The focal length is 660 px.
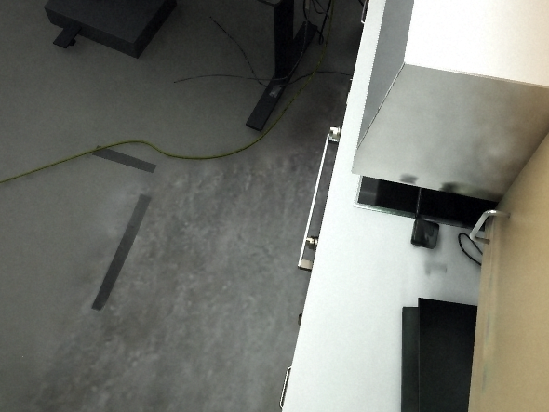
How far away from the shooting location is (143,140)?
9.135 feet

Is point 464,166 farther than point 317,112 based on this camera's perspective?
No

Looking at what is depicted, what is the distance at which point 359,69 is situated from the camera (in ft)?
6.158

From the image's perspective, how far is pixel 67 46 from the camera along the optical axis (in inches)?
114.90

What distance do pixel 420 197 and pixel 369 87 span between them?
68.0 centimetres

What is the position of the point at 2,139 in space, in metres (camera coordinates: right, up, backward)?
(-1.163, 0.286, -2.789)

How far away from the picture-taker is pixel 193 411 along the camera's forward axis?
2.300m

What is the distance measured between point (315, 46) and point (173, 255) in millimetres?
1184

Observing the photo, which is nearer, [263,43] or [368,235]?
[368,235]

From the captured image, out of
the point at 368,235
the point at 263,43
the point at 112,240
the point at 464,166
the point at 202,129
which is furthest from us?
the point at 263,43

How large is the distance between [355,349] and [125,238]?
133.2cm

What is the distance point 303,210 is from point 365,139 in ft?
5.444

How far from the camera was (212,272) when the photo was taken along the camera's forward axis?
252.6 cm

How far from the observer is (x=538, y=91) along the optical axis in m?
0.806

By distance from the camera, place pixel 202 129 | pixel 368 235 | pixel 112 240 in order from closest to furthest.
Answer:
pixel 368 235 < pixel 112 240 < pixel 202 129

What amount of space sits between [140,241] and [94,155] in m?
0.452

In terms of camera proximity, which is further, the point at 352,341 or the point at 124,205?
the point at 124,205

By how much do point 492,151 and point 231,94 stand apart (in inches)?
80.90

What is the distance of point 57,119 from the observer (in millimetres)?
2832

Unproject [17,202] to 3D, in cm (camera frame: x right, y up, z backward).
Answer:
(-104.7, 1.5, -265.7)

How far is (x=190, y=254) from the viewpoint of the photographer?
255.8cm

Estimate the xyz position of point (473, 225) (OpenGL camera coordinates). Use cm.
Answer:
(50.1, -4.9, -165.8)

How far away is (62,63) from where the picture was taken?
2.963m
